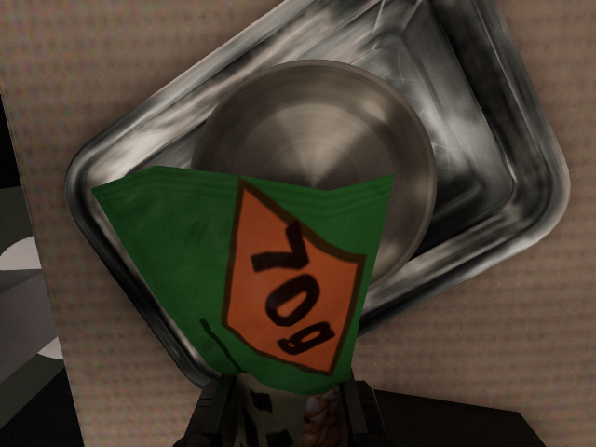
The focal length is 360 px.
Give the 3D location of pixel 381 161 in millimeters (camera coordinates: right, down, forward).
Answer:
(50, -37, 217)

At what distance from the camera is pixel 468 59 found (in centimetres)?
20.1

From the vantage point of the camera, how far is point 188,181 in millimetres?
118

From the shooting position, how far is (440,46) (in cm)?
20.4

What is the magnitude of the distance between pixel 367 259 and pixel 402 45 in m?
0.140

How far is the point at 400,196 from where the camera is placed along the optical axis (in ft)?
0.723

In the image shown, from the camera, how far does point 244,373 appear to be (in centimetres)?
14.0

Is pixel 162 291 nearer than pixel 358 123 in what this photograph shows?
Yes

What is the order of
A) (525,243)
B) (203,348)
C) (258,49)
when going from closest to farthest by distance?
(203,348), (258,49), (525,243)

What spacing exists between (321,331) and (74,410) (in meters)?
0.611

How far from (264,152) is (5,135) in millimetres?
313

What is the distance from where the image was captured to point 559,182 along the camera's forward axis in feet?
0.675

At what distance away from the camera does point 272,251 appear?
0.382ft

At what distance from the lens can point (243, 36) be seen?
189 mm

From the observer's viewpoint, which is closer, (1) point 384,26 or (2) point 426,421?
(1) point 384,26

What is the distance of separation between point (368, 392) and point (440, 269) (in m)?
0.106

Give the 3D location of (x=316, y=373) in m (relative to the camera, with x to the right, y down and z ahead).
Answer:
(0.007, 0.057, 0.136)
